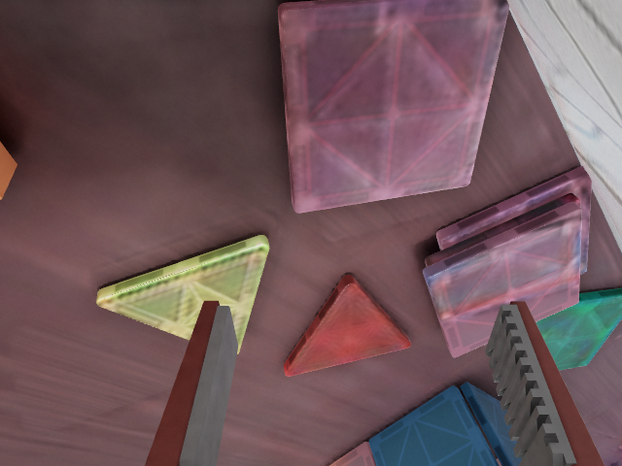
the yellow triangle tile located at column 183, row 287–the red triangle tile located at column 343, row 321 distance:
81 mm
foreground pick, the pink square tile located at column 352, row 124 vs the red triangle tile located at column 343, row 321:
the pink square tile
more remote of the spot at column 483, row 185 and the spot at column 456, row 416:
the spot at column 456, row 416
